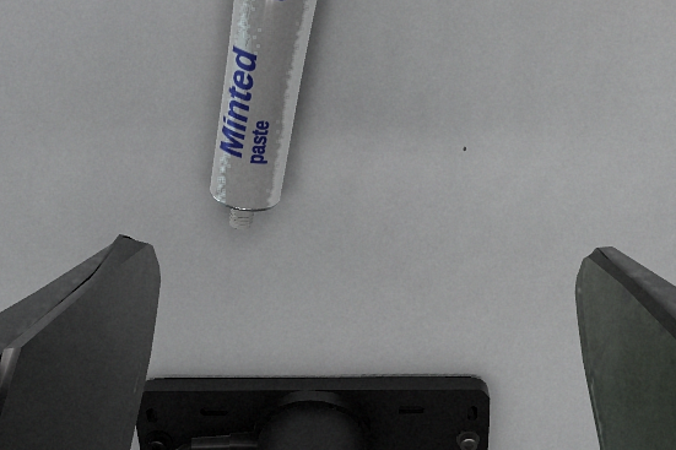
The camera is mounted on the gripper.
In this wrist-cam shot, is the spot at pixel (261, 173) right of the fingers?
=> Nope
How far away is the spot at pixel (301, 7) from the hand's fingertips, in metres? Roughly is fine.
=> Straight-line range from the fingertips to the spot at pixel (301, 7): 0.26 metres.
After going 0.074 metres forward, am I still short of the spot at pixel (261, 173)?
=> Yep
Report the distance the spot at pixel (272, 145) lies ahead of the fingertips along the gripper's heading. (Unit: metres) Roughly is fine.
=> In the pointing direction, the distance still to close between the jaws and the spot at pixel (272, 145) is 0.18 metres.
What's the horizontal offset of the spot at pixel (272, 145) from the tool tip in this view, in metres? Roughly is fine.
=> The horizontal offset in the image from the tool tip to the spot at pixel (272, 145) is 0.05 metres left.
